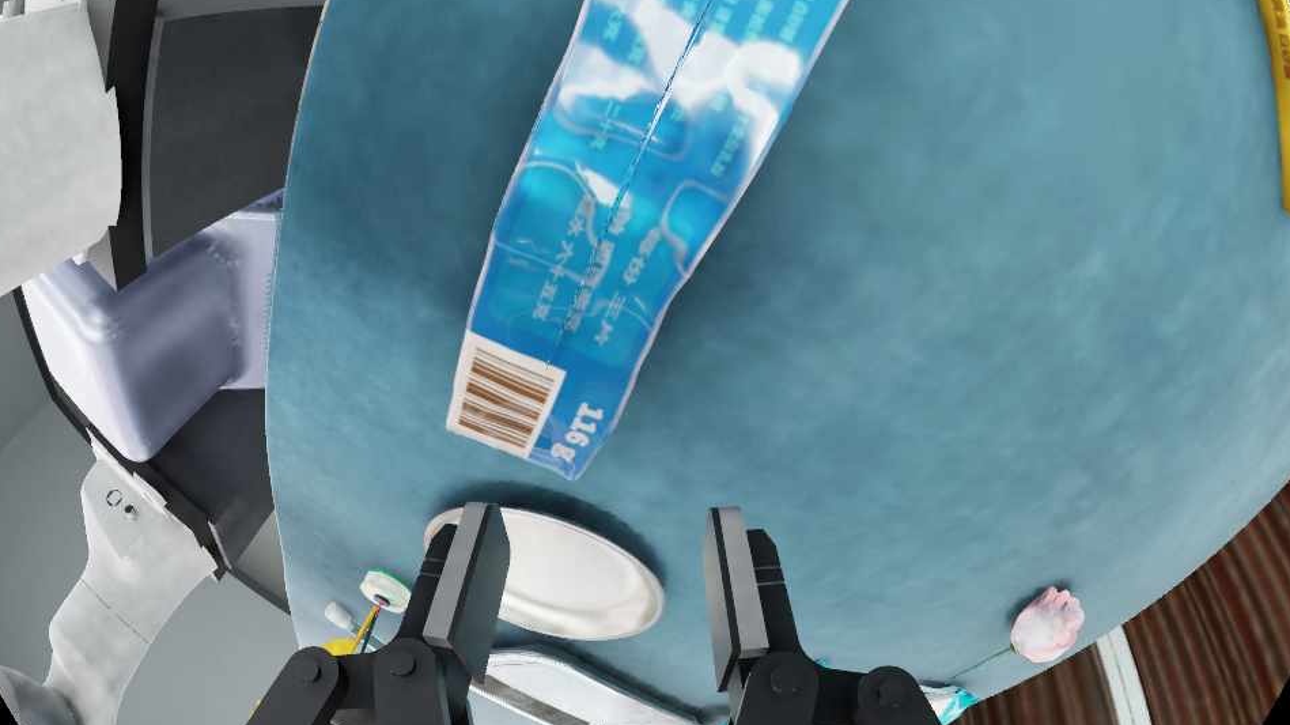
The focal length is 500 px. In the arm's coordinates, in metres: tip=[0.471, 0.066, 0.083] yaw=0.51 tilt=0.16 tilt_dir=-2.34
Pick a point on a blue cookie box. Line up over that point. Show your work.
Blue cookie box: pixel (581, 304)
Going straight down, the gripper lands at: (648, 357)
Offset right in the image ≈ -0.010 m
Offset up in the image ≈ 0.044 m
Image right, in the arm's axes = (cos(yaw), sin(yaw)) = (cos(0.51), sin(0.51)) = (0.873, 0.488)
Image up, in the arm's axes = (-sin(yaw), cos(yaw)) = (-0.488, 0.873)
Move = offset right * image right + offset up * image up = -0.010 * (0.873, 0.488) + 0.044 * (-0.488, 0.873) = (-0.030, 0.034) m
New position = tip + move = (0.471, 0.066) + (-0.030, 0.034) = (0.441, 0.100) m
Distance to move = sqrt((-0.030)^2 + 0.034^2) = 0.045 m
Lined up before the move (within 0.02 m)? 0.045 >= 0.02, so no
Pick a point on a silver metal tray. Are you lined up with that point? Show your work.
Silver metal tray: pixel (572, 705)
Going straight down, the gripper lands at: (648, 357)
Offset right in the image ≈ -0.071 m
Offset up in the image ≈ -0.431 m
Image right, in the arm's axes = (cos(yaw), sin(yaw)) = (cos(0.51), sin(0.51)) = (0.873, 0.488)
Image up, in the arm's axes = (-sin(yaw), cos(yaw)) = (-0.488, 0.873)
Move = offset right * image right + offset up * image up = -0.071 * (0.873, 0.488) + (-0.431) * (-0.488, 0.873) = (0.148, -0.411) m
New position = tip + move = (0.471, 0.066) + (0.148, -0.411) = (0.619, -0.345) m
Distance to move = sqrt(0.148^2 + (-0.411)^2) = 0.437 m
Lined up (within 0.02 m)? 0.437 >= 0.02, so no
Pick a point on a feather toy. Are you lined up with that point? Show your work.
Feather toy: pixel (385, 592)
Going straight down, the gripper lands at: (648, 357)
Offset right in the image ≈ -0.185 m
Offset up in the image ≈ -0.215 m
Image right, in the arm's axes = (cos(yaw), sin(yaw)) = (cos(0.51), sin(0.51)) = (0.873, 0.488)
Image up, in the arm's axes = (-sin(yaw), cos(yaw)) = (-0.488, 0.873)
Move = offset right * image right + offset up * image up = -0.185 * (0.873, 0.488) + (-0.215) * (-0.488, 0.873) = (-0.057, -0.278) m
New position = tip + move = (0.471, 0.066) + (-0.057, -0.278) = (0.414, -0.212) m
Distance to move = sqrt((-0.057)^2 + (-0.278)^2) = 0.284 m
Lined up (within 0.02 m)? 0.284 >= 0.02, so no
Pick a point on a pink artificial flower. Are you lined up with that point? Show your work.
Pink artificial flower: pixel (1044, 618)
Going straight down, the gripper lands at: (648, 357)
Offset right in the image ≈ 0.253 m
Offset up in the image ≈ -0.158 m
Image right, in the arm's axes = (cos(yaw), sin(yaw)) = (cos(0.51), sin(0.51)) = (0.873, 0.488)
Image up, in the arm's axes = (-sin(yaw), cos(yaw)) = (-0.488, 0.873)
Move = offset right * image right + offset up * image up = 0.253 * (0.873, 0.488) + (-0.158) * (-0.488, 0.873) = (0.298, -0.014) m
New position = tip + move = (0.471, 0.066) + (0.298, -0.014) = (0.769, 0.052) m
Distance to move = sqrt(0.298^2 + (-0.014)^2) = 0.298 m
Lined up (within 0.02 m)? 0.298 >= 0.02, so no
